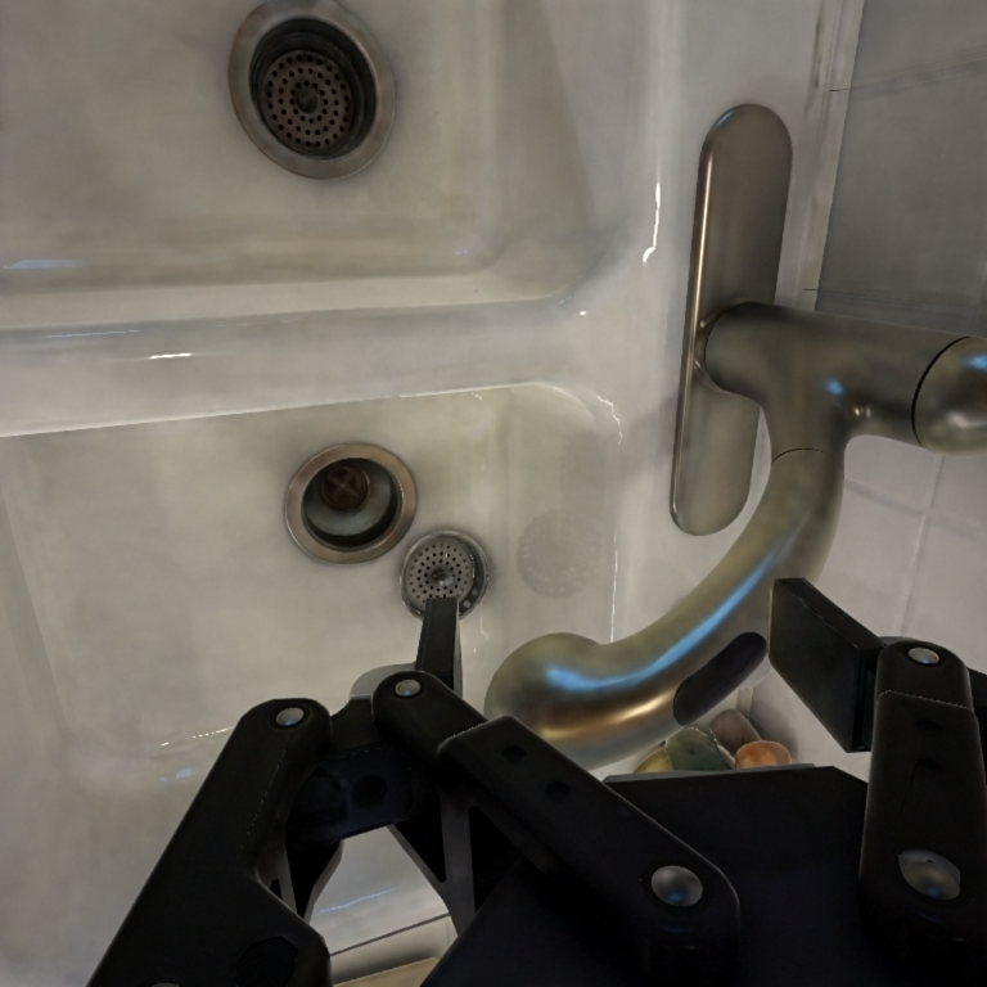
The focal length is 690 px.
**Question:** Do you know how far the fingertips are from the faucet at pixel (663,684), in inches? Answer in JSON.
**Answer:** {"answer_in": 3.0}

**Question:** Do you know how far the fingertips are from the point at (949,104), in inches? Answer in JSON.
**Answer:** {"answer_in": 13.6}

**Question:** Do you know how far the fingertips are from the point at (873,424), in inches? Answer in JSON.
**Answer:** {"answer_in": 8.4}

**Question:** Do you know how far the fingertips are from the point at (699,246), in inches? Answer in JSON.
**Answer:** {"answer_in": 11.9}

